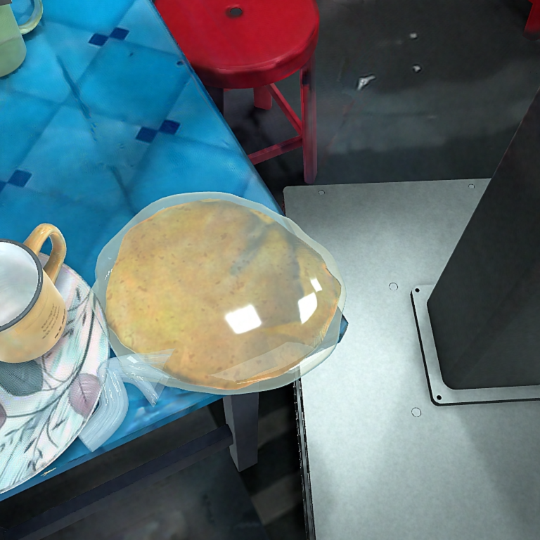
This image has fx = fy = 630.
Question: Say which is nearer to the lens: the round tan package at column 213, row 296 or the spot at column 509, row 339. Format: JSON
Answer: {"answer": "round tan package at column 213, row 296"}

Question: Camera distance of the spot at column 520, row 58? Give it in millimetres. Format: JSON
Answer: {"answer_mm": 1743}

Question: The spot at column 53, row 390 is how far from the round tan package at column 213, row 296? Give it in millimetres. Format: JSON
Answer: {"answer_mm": 159}

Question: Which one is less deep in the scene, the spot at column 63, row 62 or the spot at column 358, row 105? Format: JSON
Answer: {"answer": "spot at column 63, row 62"}

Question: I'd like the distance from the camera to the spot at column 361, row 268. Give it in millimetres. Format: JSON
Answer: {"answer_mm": 936}

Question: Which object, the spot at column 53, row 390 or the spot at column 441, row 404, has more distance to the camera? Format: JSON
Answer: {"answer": "spot at column 441, row 404"}

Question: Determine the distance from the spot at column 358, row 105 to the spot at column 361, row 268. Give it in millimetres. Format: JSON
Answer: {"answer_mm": 832}

